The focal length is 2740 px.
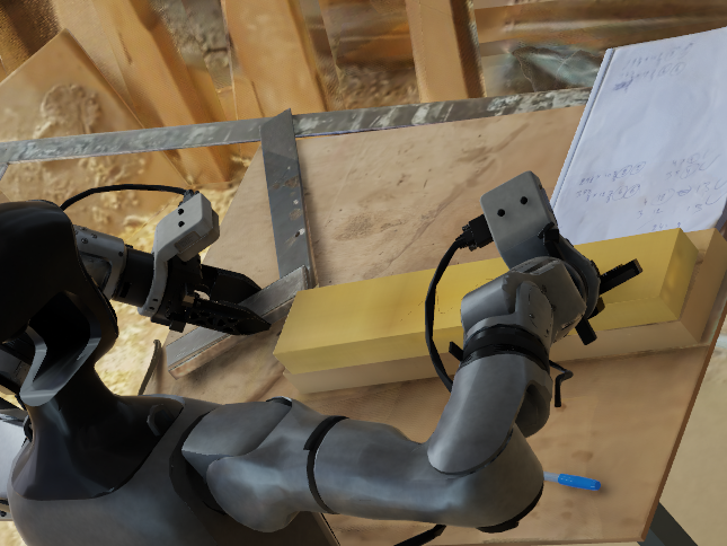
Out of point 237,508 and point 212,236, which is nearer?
point 237,508

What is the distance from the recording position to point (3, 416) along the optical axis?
2.140 meters

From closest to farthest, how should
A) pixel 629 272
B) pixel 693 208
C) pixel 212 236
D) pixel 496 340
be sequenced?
pixel 496 340 < pixel 629 272 < pixel 693 208 < pixel 212 236

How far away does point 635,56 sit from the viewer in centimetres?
238.1

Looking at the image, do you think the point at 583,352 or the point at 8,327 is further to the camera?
the point at 583,352

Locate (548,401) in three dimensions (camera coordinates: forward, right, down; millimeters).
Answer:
(1859, 125, 87)

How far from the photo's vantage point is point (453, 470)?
1804 mm

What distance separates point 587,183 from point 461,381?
48.9cm

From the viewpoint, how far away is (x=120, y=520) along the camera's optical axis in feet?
6.471

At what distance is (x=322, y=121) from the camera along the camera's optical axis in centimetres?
263.2

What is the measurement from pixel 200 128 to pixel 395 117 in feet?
0.868

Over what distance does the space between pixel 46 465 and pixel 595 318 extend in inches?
17.59

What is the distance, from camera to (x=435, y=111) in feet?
8.327

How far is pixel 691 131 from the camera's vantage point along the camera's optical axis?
2.274 m

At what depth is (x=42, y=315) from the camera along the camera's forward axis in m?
2.043

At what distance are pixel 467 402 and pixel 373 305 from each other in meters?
0.461

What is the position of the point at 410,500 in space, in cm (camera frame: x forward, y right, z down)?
(182.8, 3.2, 15.1)
